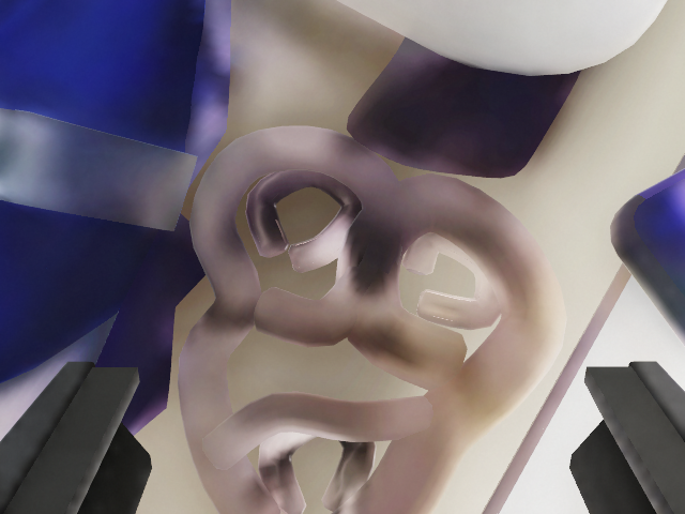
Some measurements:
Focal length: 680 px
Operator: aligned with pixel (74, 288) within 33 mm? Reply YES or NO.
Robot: NO.
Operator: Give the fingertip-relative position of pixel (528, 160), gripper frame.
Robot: Right: 40 mm; up: 30 mm; forward: 44 mm.
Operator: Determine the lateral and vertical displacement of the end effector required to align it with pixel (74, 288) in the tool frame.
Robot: Left: 59 mm; up: 10 mm.
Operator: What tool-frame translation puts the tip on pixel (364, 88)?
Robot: Right: 2 mm; up: 43 mm; forward: 66 mm.
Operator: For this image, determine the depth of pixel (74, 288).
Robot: 141 mm.
